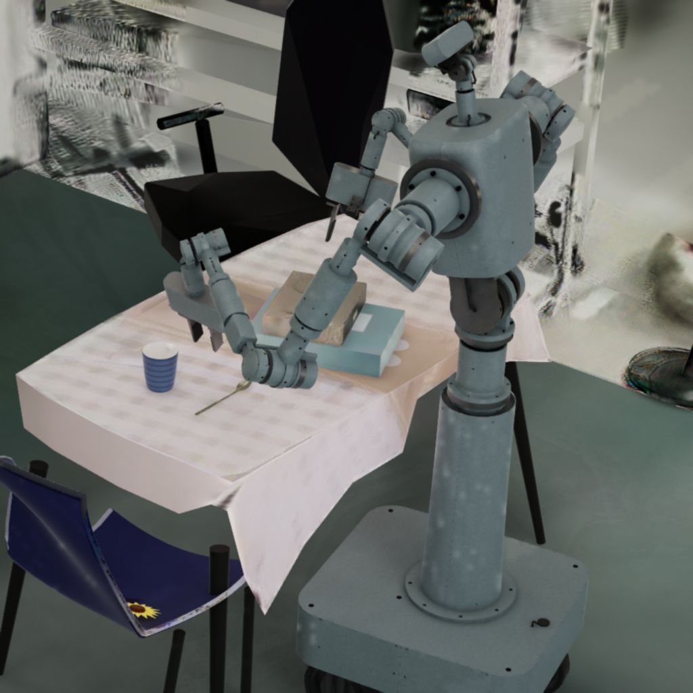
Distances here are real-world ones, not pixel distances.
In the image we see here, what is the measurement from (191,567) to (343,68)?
1.929 meters

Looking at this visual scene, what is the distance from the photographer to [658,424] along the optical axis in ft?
18.731

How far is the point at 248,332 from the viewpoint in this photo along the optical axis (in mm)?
3754

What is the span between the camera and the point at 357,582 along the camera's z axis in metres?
4.346

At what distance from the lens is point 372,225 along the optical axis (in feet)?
11.581

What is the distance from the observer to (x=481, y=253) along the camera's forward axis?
379.9 cm

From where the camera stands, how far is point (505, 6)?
5.627m

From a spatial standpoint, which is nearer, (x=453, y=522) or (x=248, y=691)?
(x=453, y=522)

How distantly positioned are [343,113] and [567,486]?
1.266m

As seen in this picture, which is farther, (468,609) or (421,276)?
(468,609)

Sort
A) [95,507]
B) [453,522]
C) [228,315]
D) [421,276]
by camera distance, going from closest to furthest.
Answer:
[421,276], [228,315], [453,522], [95,507]

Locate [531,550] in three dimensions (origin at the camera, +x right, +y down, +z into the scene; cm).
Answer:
(43.3, 47.7, 449.0)

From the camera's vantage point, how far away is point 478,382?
4.022 metres

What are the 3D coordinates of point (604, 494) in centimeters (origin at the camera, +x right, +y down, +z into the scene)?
(71.8, 41.3, 536.1)

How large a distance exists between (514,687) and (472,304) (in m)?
0.840

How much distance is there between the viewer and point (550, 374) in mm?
5943

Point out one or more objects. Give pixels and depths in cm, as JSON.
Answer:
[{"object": "flat light blue box", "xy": [386, 329], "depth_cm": 439.7}, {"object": "dark blue chair", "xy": [103, 567], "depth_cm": 375.9}, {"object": "blue mug", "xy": [155, 374], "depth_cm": 417.9}]

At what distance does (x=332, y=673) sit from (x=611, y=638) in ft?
2.813
